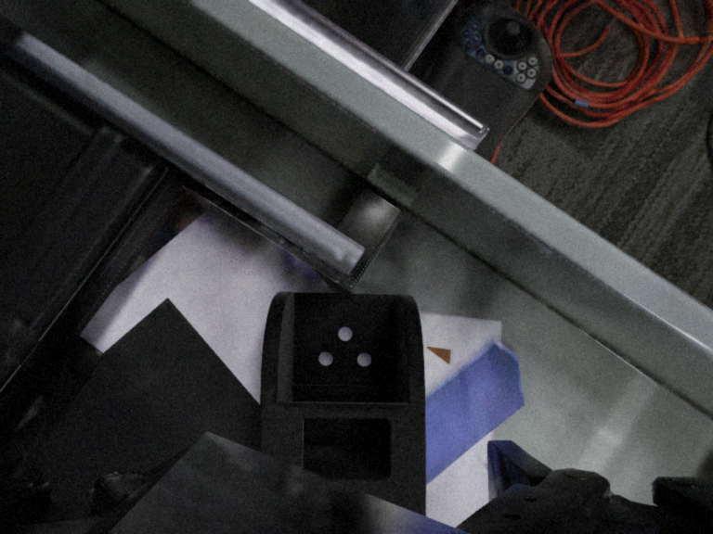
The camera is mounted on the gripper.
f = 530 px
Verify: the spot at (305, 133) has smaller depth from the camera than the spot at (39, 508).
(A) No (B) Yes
A
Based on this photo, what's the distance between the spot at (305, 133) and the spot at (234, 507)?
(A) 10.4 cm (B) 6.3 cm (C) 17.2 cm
C
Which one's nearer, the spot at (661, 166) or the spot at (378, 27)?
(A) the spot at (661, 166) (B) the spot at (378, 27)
B
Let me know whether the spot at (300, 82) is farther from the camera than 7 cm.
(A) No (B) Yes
B
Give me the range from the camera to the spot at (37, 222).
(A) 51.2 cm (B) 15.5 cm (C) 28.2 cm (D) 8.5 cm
B
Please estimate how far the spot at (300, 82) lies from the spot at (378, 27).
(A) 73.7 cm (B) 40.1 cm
B
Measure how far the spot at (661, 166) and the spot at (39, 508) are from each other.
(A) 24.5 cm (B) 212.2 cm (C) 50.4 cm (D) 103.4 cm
D
